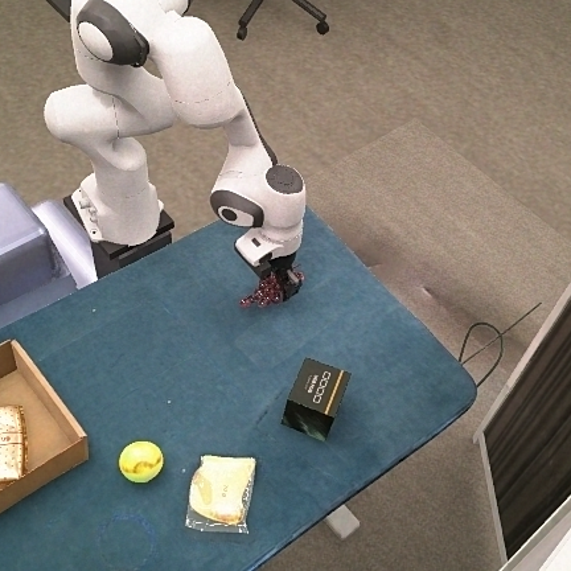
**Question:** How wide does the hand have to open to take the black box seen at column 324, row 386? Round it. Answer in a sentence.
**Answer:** The black box seen at column 324, row 386 measures 0.1 meters across.

